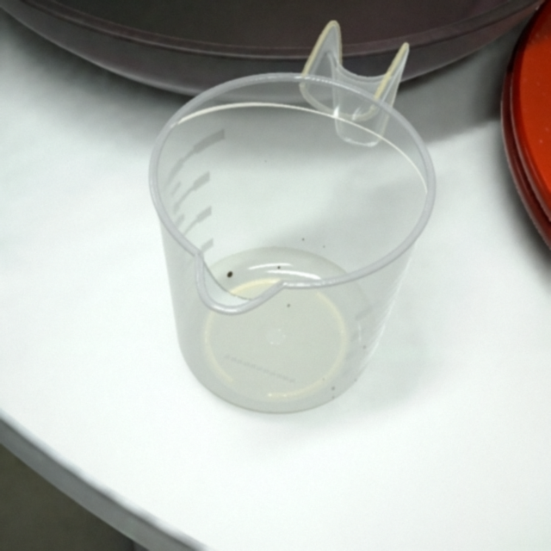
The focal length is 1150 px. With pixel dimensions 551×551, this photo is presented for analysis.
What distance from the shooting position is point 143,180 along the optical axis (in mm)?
440

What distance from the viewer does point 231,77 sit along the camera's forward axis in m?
0.42

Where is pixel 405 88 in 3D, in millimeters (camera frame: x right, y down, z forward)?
(54, -78, 480)

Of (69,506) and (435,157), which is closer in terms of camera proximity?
(435,157)

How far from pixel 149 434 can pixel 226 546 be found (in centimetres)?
4.6

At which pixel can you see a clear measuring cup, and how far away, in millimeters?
(219,162), 374 millimeters

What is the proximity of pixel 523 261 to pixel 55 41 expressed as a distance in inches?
7.73

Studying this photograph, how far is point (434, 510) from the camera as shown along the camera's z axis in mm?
364

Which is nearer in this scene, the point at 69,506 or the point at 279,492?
the point at 279,492

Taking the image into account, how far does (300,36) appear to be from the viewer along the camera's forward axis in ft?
1.60

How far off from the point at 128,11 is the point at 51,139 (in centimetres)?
7.7

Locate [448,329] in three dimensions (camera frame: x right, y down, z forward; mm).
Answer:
(61, 19, 407)

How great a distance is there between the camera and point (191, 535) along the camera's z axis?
354mm

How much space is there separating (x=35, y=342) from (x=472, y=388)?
15.0 cm

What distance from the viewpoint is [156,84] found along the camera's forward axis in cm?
45.1

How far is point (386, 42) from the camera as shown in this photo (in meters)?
0.41

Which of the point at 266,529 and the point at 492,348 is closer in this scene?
the point at 266,529

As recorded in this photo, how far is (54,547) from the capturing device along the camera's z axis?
1120 mm
